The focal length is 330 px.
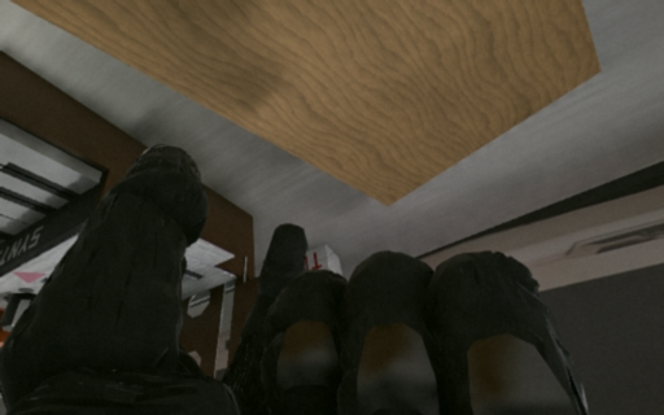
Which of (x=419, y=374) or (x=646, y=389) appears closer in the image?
(x=419, y=374)

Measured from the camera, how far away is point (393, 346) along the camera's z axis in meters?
0.043

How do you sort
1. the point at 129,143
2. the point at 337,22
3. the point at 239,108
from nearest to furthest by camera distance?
the point at 337,22 < the point at 239,108 < the point at 129,143

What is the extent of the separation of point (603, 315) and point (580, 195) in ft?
0.563

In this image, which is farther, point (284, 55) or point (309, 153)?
point (309, 153)

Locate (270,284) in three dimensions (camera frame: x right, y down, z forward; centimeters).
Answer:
(-2.3, 2.9, 12.5)

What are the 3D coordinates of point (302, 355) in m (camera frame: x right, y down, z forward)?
(-0.004, 0.022, 0.049)

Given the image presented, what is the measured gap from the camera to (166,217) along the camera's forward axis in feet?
0.231

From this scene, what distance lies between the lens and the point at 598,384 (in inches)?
15.53

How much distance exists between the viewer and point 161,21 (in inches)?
4.92

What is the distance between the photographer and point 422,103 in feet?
0.584

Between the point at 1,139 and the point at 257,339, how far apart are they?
193 mm

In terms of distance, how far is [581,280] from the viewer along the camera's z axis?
0.445m

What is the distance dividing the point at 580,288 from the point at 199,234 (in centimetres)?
52.3

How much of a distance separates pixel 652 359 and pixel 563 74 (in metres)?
0.400

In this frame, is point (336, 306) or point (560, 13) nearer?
point (336, 306)

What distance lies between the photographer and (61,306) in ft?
0.146

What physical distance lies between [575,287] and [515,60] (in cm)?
40.8

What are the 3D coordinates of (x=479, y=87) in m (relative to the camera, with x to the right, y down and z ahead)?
(0.078, -0.064, 0.176)

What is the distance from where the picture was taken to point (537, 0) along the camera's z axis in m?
0.143

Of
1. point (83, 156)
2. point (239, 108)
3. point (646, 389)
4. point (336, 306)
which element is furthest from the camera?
point (646, 389)

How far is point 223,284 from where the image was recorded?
1.051 ft

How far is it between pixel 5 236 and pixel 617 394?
62.5 centimetres
